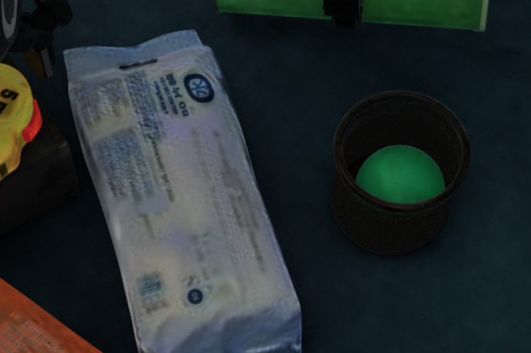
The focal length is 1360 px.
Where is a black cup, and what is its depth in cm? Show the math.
Position in the image: (415, 232)
Edges: (397, 256), (405, 90)
Span in the image = √((405 − 397)² + (256 − 90)²) = 166 px
Actual span ≈ 12.1 cm
Depth = focal length × actual span ÷ span in the image = 1360 × 12.1 ÷ 166 = 99.1 cm
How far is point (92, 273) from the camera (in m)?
0.962
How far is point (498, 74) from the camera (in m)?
1.034
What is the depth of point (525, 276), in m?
0.961
